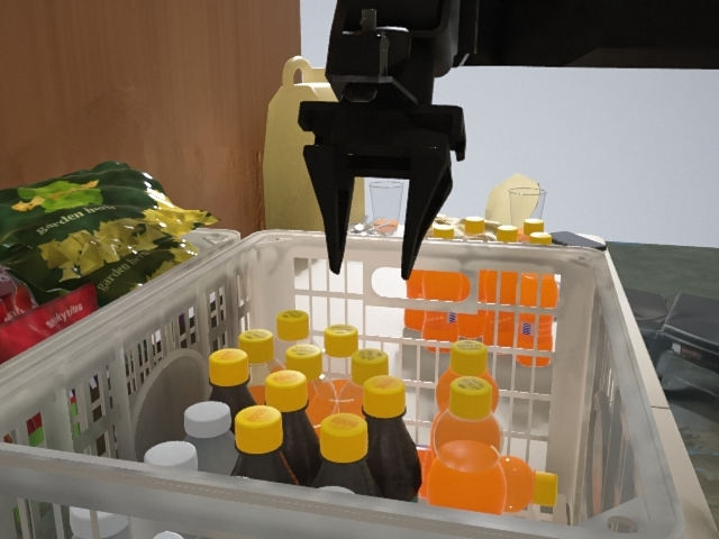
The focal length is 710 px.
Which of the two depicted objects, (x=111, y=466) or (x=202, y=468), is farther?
(x=202, y=468)

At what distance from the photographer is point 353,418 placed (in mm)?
421

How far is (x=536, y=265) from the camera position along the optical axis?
0.606 m

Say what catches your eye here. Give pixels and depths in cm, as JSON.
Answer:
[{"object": "orange bottle", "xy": [456, 471], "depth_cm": 47.2}, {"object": "white drink crate", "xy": [620, 473], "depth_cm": 35.6}, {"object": "green snack bag", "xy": [124, 213], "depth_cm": 57.2}]

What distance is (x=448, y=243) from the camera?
620mm

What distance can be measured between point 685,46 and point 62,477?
64.9cm

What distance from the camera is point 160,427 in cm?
49.1

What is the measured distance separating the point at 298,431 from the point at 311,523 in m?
0.220

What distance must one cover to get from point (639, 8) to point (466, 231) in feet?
1.332

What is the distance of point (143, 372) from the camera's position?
1.678 feet

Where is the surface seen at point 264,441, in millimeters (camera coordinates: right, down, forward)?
(-56, 101, 415)

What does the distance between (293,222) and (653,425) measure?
125.2 centimetres

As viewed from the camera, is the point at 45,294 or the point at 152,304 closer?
the point at 152,304

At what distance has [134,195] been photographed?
1.972 ft

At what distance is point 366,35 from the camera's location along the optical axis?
357mm

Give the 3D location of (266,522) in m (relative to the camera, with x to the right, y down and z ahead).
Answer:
(-0.034, 0.093, 0.259)

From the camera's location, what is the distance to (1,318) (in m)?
0.487

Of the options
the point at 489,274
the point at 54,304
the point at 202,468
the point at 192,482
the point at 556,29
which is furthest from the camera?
the point at 489,274
